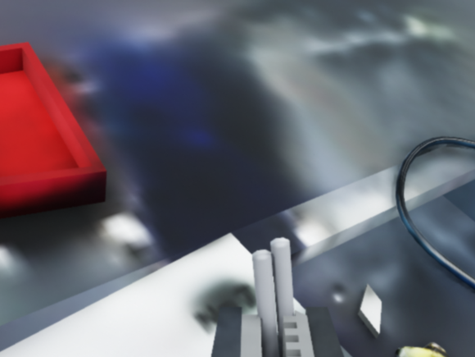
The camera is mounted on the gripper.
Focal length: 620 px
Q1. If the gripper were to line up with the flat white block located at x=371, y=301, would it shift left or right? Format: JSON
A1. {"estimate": "right"}

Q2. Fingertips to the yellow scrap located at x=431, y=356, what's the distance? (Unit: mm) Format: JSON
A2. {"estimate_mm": 362}

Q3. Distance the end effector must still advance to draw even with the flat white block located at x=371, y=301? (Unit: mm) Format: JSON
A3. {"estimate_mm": 327}

